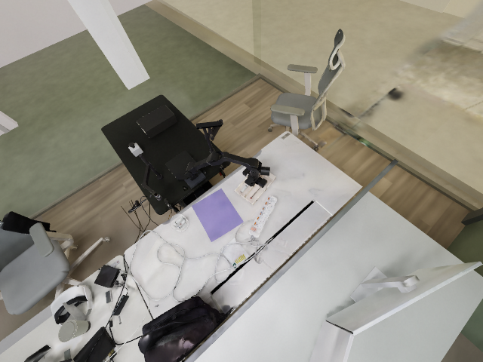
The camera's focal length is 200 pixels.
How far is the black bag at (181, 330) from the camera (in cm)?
82.6
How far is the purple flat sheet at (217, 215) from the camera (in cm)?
151.4
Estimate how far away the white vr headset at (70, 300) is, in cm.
110.3
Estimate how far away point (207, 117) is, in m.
2.94
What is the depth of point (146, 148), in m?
1.78
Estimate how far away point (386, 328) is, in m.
1.06
